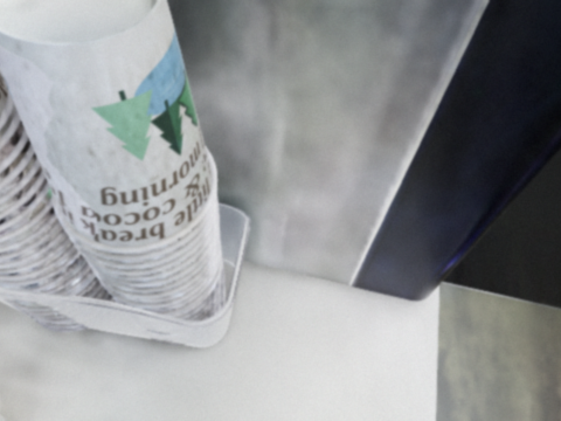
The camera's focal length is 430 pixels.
[INFO] pixel x=144, y=21 depth from viewpoint: 14 centimetres
[INFO] camera depth of pixel x=302, y=322: 40 centimetres
[INFO] pixel x=172, y=250 depth (from camera): 23 centimetres
[INFO] pixel x=43, y=45 vs pixel x=380, y=273 closest: pixel x=43, y=45
[INFO] dist pixel x=422, y=340 to pixel x=144, y=21: 36 centimetres
[INFO] camera range to pixel x=212, y=390: 36 centimetres
